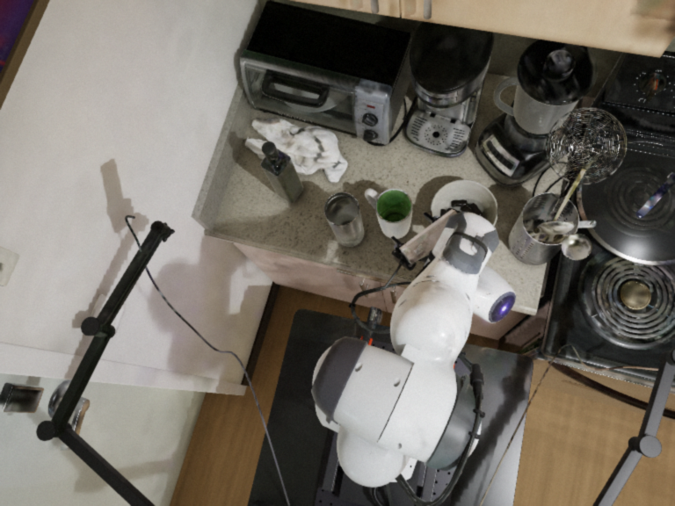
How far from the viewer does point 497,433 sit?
1.375m

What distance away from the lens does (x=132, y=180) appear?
3.763ft

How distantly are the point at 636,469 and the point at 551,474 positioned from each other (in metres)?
0.288

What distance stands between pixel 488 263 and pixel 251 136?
2.327 feet

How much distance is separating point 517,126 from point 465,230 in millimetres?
466

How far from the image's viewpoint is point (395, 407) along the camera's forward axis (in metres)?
0.691

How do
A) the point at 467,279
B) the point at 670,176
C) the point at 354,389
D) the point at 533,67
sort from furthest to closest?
the point at 670,176
the point at 533,67
the point at 467,279
the point at 354,389

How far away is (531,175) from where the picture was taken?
1.433 meters

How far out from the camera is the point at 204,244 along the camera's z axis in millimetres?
1554

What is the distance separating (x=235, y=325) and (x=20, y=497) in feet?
2.678

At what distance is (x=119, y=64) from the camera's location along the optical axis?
1.021 metres

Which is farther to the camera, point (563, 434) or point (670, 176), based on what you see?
point (563, 434)

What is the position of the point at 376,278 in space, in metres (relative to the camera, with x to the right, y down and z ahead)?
(0.102, 0.067, 1.518)

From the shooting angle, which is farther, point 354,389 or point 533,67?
point 533,67

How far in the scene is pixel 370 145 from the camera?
1.538 meters

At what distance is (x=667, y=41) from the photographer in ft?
2.774

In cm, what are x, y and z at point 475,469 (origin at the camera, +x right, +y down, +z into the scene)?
(32.0, 50.4, 136.0)
